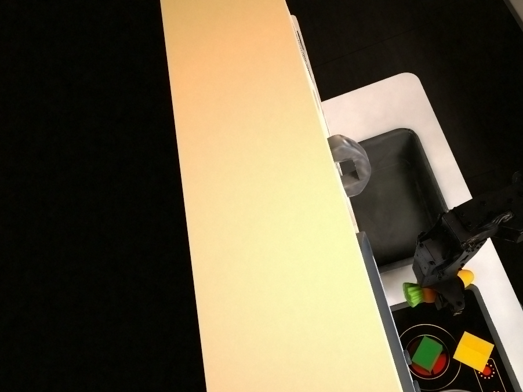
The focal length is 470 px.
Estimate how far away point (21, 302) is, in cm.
111.6
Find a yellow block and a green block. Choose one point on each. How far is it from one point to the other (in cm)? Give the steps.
Yellow block: at (470, 351), depth ≈ 61.8 cm
Green block: at (428, 356), depth ≈ 63.0 cm
Gap in the image plane ≈ 5.3 cm
Depth gap = 63.0 - 61.8 = 1.2 cm
Total distance = sqrt(gap in the image plane^2 + depth gap^2) = sqrt(5.3^2 + 1.2^2) = 5.4 cm
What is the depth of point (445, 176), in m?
0.766
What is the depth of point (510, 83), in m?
1.281
